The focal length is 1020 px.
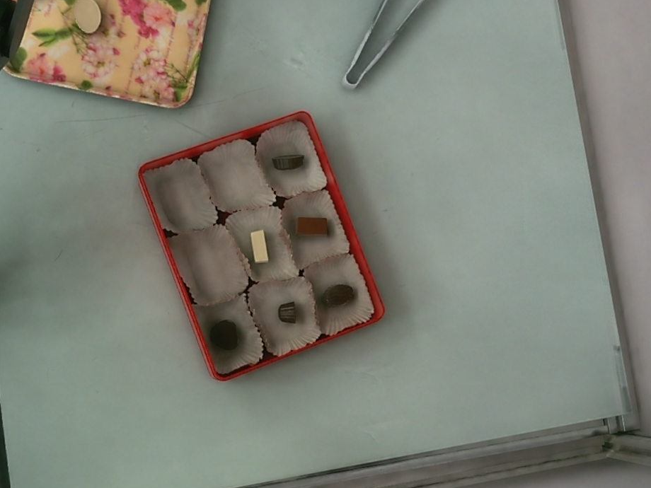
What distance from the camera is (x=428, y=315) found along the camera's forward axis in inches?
46.76

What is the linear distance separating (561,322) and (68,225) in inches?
22.83

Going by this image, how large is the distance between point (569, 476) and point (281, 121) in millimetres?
521

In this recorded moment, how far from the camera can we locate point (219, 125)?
1.170 metres

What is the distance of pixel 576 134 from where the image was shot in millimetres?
1246

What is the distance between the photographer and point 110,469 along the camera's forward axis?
1107mm

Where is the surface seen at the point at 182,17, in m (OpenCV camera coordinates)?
(-0.164, -0.259, 1.171)

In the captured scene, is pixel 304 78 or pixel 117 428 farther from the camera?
pixel 304 78

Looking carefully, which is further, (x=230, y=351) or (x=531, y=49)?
(x=531, y=49)

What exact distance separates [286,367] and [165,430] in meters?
0.149

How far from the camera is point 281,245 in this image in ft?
3.813

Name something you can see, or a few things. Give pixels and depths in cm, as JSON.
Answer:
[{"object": "white paper cup", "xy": [266, 146], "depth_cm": 117.0}, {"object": "dark brown chocolate", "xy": [332, 294], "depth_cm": 114.9}]

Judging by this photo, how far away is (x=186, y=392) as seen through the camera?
1130 mm

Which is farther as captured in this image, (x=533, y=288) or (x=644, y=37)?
(x=533, y=288)

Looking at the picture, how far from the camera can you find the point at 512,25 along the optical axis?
1247mm

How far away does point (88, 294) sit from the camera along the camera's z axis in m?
1.123

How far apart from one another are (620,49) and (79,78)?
614 millimetres

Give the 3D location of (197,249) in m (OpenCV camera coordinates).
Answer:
(-0.143, 0.006, 1.148)
